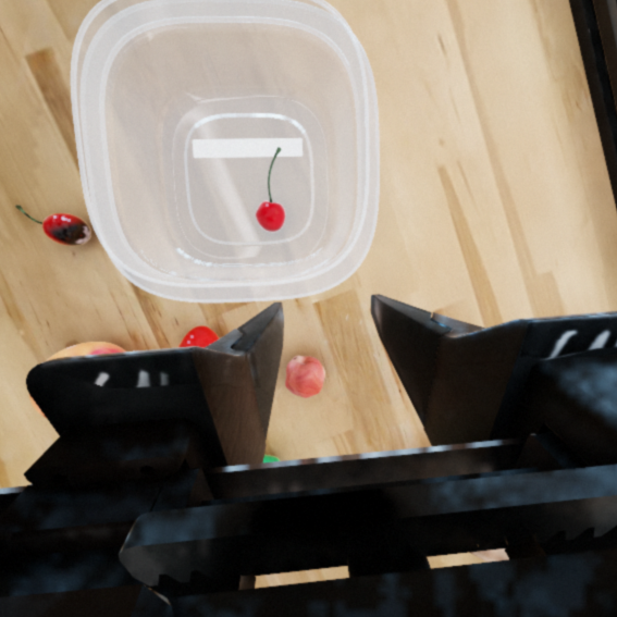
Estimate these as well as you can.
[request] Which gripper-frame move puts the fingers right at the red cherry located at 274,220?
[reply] In the tool frame, the red cherry located at 274,220 is offset from the fingertips by 3.1cm left, 3.6cm up and 7.0cm forward.
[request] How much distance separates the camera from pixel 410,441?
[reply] Looking through the camera, pixel 410,441 is about 21.1cm away.
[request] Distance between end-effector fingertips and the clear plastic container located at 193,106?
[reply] The straight-line distance between the gripper tips and the clear plastic container located at 193,106 is 18.9cm.
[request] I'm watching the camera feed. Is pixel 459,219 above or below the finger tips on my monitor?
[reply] In the frame, pixel 459,219 is above the finger tips.
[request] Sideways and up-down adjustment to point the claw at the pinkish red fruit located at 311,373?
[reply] Aligning the claw with the pinkish red fruit located at 311,373 in the gripper frame takes 0.7cm left and 7.1cm down.
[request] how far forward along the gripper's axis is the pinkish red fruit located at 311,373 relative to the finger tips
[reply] The axial distance from the jaws to the pinkish red fruit located at 311,373 is 3.2cm.
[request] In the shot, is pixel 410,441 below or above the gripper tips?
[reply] Pixel 410,441 appears below the gripper tips in the shot.
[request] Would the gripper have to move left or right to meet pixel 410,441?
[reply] Relative to the end effector, pixel 410,441 falls on the right.
